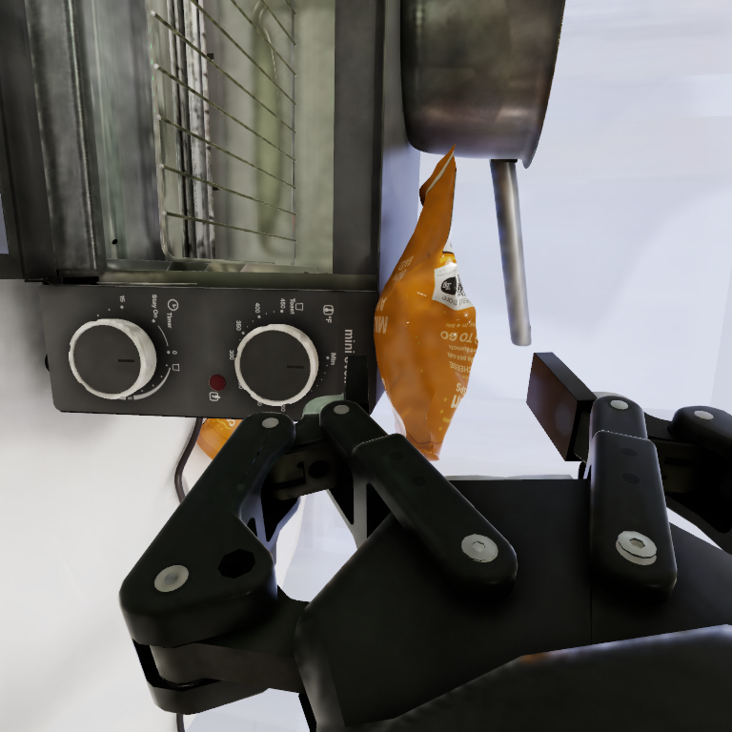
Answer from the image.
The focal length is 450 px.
What's the lateral misalignment of the black power cord at column 193, row 440 relative to the jaws, in mm?
left: 195 mm

would 90 mm of forward travel leave the gripper short of the silver saucepan at column 506, row 48
yep

how to center the jaws on the silver saucepan at column 506, row 48? left or right, up or down, how much
(in mm)
right: 44 mm and up: 126 mm

lateral offset of the orange snack bag at column 429, row 361 from the gripper fingers, in mm?
left: 2 mm

Please give the horizontal and the vertical move that line up the jaws with the surface at column 303, row 88. (in mm)
left: 86 mm and up: 135 mm

Q: in the end effector's frame, how should the end effector translate to align with the surface at column 154, row 194, in mm?
left: 184 mm and up: 50 mm

